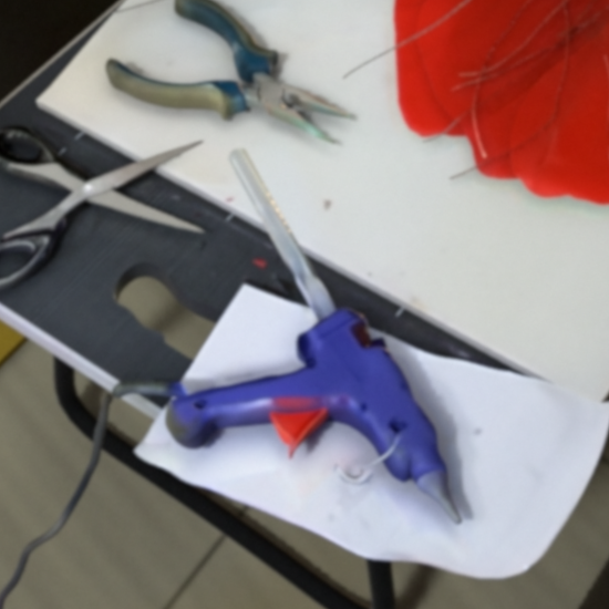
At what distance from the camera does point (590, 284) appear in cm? 68.2 centimeters
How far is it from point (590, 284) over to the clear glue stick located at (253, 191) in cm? 19.6 centimeters
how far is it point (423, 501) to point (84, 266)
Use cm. 24.0 centimeters
